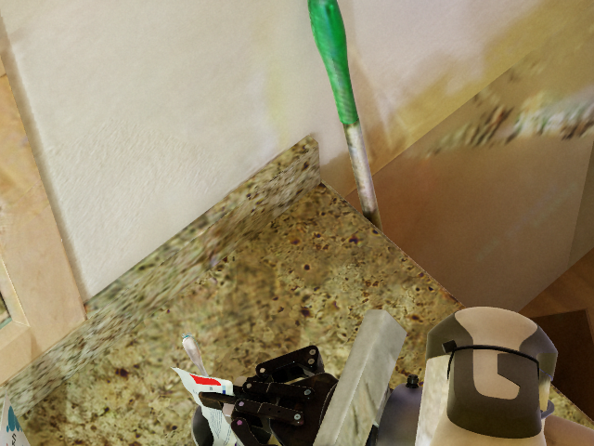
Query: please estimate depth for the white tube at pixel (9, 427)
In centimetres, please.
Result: The camera is separated from the white tube at pixel (9, 427) by 134 centimeters.
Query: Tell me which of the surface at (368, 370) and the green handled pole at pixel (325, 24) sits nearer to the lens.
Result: Checking the surface at (368, 370) against the green handled pole at pixel (325, 24), the one with less depth is the surface at (368, 370).
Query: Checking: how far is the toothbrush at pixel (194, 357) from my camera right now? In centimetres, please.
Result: In camera coordinates, the toothbrush at pixel (194, 357) has a depth of 138 centimeters.
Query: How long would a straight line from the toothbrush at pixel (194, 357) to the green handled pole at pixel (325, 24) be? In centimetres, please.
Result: The estimated distance from the green handled pole at pixel (325, 24) to the toothbrush at pixel (194, 357) is 34 centimeters.
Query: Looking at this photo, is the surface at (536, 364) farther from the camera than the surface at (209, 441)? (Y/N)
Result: N
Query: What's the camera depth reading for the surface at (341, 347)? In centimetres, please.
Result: The surface at (341, 347) lies at roughly 156 centimeters from the camera.
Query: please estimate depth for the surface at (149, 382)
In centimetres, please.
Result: Along the camera's viewing axis, the surface at (149, 382) is 155 centimeters out.
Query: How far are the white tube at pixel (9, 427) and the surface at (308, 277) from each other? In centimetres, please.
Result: Measured point to point, the white tube at pixel (9, 427) and the surface at (308, 277) are 40 centimeters apart.
